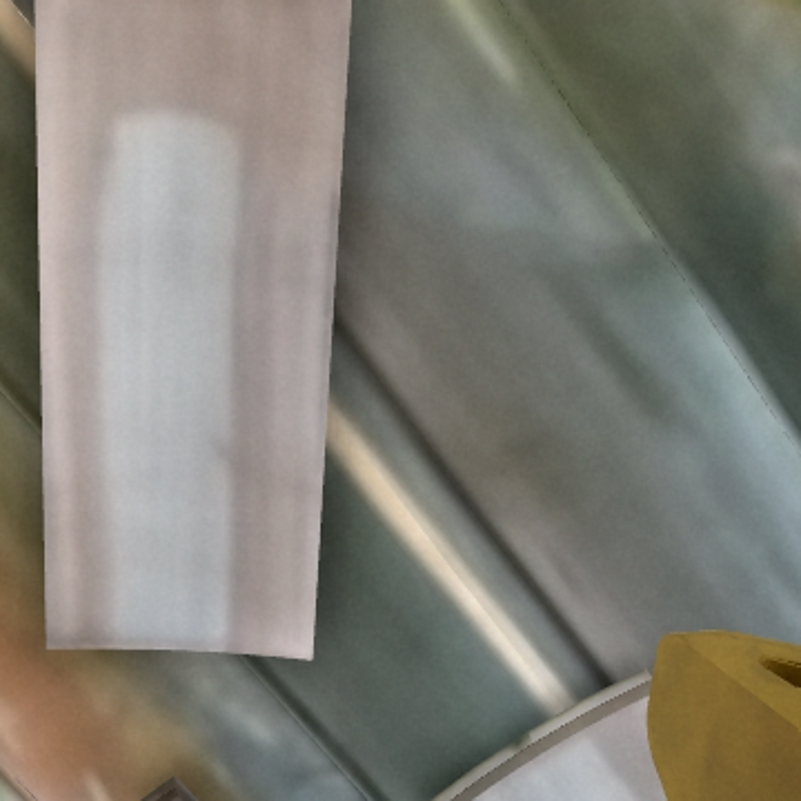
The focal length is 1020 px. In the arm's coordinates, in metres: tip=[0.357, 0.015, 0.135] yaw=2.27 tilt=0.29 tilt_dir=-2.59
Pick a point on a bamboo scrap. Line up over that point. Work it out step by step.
Bamboo scrap: at (210, 150)
Where the gripper would land: (241, 496)
Offset right in the image: about -0.001 m
Offset up in the image: about 0.053 m
Image right, in the arm's axes = (cos(yaw), sin(yaw)) = (cos(2.27), sin(2.27)) = (-0.644, 0.765)
Image up, in the arm's axes = (-sin(yaw), cos(yaw)) = (-0.765, -0.644)
Move = offset right * image right + offset up * image up = -0.001 * (-0.644, 0.765) + 0.053 * (-0.765, -0.644) = (-0.040, -0.035) m
Target = tip + move = (0.357, 0.015) + (-0.040, -0.035) = (0.317, -0.020) m
Distance to move = sqrt((-0.040)^2 + (-0.035)^2) = 0.053 m
Lined up before moving (within 0.02 m)? 0.053 >= 0.02, so no
